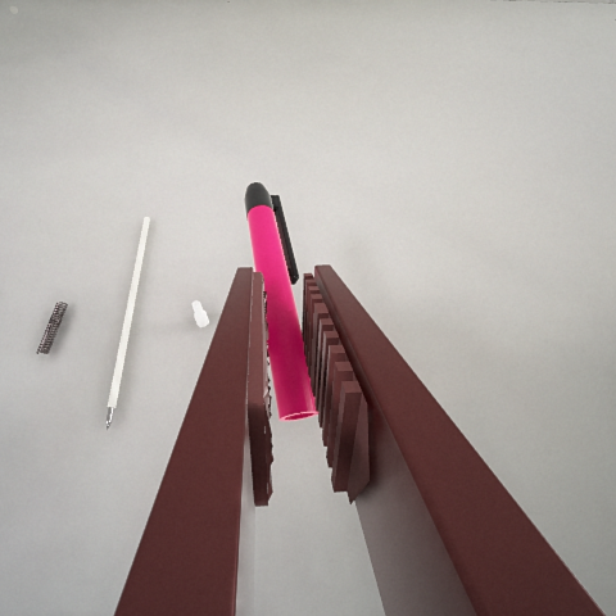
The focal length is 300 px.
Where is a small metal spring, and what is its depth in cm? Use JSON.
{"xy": [55, 318], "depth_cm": 13.2}
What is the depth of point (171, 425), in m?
0.116
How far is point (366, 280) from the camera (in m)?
0.151
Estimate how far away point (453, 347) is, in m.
0.135
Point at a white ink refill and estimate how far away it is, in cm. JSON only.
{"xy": [144, 235], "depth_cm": 15.8}
